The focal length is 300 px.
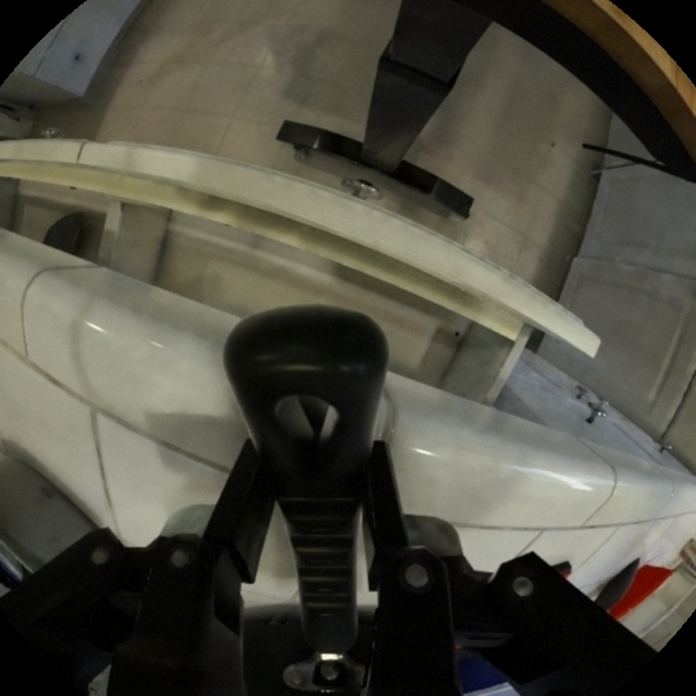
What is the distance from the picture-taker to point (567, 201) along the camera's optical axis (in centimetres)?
86.6

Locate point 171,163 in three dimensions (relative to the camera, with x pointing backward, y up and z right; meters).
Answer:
(-0.108, 0.089, -0.086)

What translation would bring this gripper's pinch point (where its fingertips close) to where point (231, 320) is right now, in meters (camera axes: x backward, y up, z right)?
(-0.035, 0.046, -0.040)

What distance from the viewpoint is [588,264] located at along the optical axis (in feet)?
2.507

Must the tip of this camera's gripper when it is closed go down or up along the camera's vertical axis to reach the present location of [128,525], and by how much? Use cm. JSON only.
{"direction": "down", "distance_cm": 6.2}

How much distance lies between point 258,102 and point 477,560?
3.947ft

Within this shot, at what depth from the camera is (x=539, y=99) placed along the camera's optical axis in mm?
723

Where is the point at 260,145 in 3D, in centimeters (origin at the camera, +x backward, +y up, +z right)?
(-81.0, 67.4, -29.1)

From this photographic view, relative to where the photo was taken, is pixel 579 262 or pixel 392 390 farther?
pixel 579 262

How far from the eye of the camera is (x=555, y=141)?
2.573 ft

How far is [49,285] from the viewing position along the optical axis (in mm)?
74

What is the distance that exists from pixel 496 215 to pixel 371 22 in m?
0.901

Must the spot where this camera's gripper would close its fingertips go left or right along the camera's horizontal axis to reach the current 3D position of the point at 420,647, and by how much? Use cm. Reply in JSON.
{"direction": "right", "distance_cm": 2.0}

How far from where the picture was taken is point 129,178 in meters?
0.148

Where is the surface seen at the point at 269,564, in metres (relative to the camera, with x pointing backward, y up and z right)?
(-0.116, -0.106, -0.038)

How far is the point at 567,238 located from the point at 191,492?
1336 millimetres

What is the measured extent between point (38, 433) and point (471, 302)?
10.68 inches

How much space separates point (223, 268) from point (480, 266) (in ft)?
0.700

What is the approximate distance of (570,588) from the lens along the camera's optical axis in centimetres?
2.9

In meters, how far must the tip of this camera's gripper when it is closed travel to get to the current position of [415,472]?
0.034

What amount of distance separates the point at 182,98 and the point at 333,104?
1.909ft

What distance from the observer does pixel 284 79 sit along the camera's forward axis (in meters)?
0.725

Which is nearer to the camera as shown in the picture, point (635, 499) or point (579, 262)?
point (635, 499)

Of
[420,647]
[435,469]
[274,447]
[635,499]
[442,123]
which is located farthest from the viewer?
[442,123]

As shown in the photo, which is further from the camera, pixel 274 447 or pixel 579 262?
pixel 579 262

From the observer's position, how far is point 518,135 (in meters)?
0.789

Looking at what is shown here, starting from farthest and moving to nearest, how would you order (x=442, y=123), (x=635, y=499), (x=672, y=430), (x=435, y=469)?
(x=442, y=123)
(x=672, y=430)
(x=635, y=499)
(x=435, y=469)
